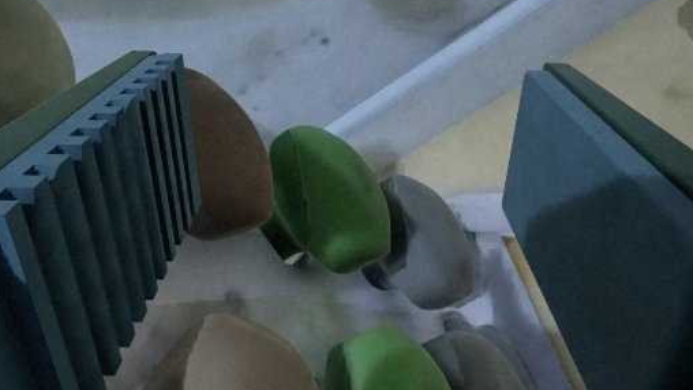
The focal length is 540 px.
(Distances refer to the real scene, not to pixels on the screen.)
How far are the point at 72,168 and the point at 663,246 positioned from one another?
0.05 m

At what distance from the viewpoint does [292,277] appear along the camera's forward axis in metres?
0.27

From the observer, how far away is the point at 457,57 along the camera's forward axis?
1.338ft

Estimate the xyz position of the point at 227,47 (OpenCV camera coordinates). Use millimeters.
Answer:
(-76, -96, 357)

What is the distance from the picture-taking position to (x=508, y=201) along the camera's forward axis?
8.3 cm

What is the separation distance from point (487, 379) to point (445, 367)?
0.02 metres

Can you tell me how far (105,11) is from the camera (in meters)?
0.31

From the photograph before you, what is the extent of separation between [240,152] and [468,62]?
0.26m

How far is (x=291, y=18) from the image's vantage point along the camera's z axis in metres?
0.35

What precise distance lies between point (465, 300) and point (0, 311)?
39.6 cm

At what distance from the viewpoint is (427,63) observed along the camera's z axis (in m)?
0.42

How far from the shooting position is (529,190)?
0.240ft

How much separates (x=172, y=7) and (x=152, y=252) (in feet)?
0.95

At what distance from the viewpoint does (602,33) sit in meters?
0.43

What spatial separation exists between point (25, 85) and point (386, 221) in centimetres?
18.0

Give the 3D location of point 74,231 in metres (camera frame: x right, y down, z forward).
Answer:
(-0.023, 0.003, 0.048)

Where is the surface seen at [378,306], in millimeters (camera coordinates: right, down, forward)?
(21, 69, 335)

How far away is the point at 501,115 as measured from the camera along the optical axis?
0.45 m
